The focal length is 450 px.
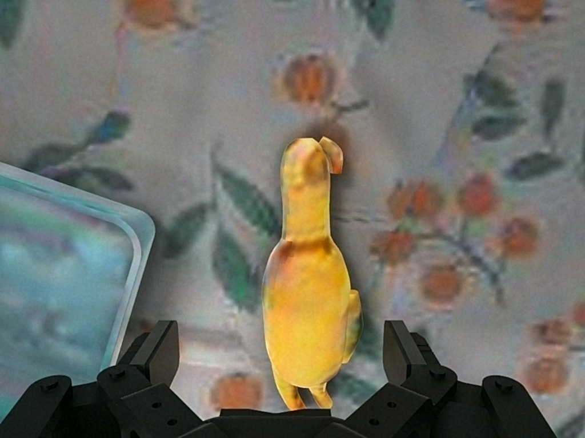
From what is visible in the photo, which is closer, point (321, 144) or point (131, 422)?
point (131, 422)

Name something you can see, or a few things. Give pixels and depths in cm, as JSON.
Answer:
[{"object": "yellow rubber chicken", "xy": [316, 304], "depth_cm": 19.6}]

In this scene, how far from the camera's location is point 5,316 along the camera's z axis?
9.25 inches

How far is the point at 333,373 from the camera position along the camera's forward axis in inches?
8.30

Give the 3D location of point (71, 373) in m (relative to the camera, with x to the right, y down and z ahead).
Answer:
(-0.118, 0.083, 0.242)

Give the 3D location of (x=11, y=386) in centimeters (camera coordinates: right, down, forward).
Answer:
(-14.1, 8.5, 22.8)

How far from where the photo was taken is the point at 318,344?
7.87 inches

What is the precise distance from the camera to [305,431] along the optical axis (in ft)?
0.385

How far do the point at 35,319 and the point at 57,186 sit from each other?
0.077 metres

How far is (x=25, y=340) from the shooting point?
0.781 feet

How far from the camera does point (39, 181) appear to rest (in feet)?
0.665

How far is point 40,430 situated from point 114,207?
0.108 meters

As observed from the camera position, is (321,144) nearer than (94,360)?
Yes

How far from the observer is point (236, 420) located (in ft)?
0.399

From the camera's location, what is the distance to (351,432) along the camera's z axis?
0.345ft

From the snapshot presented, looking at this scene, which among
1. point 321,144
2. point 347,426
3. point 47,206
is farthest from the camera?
point 47,206

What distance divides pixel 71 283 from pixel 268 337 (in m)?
0.106

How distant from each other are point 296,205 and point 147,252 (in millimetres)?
76
